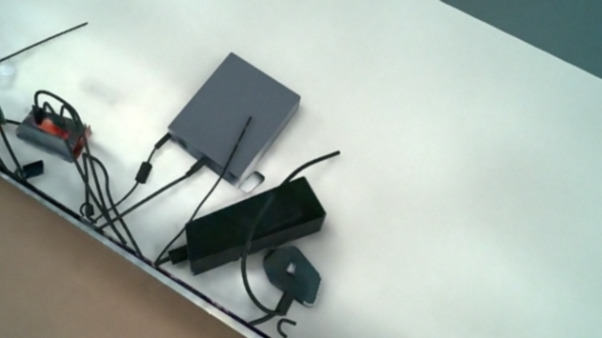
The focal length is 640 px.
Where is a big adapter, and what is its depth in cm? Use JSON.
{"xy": [290, 211], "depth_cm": 93.2}
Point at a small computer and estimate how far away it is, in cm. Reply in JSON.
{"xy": [220, 132], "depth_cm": 101.1}
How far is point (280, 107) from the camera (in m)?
1.044
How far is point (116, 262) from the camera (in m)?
0.924
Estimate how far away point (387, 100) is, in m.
1.112
